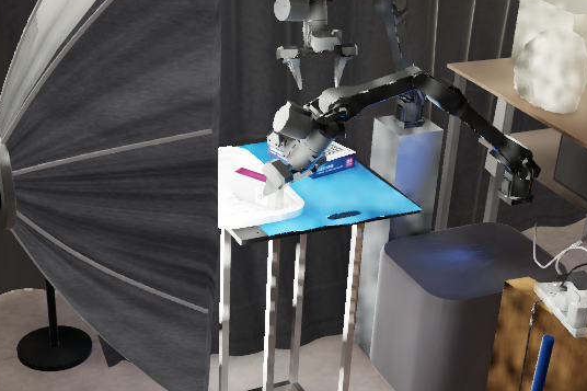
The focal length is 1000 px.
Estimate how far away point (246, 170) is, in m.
2.251
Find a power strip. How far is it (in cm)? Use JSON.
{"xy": [582, 318], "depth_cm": 234.3}
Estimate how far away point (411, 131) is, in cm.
271.1
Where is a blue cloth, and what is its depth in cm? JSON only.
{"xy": [343, 192], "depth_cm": 233.6}
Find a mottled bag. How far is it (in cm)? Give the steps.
Location: (552, 87)
Edge pixels: (538, 106), (567, 28)
Span in pixels = sqrt((567 - 538)**2 + (106 - 28)**2) = 83 px
Physical span ~ 23.0 cm
Distance from the camera = focal length * physical span / span in pixels = 1000 * 23.0 / 83 = 277.1 cm
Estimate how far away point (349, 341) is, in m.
2.474
